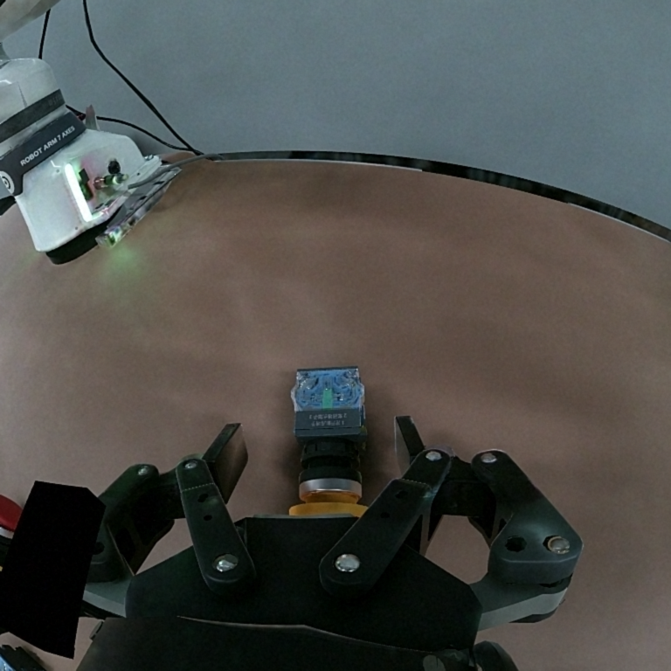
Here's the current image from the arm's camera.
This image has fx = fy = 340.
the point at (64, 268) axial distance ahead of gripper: 18 cm
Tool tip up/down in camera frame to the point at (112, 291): Up
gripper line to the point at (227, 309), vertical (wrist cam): Up by 5 cm
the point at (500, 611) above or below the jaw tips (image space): Below
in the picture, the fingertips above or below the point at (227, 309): Below
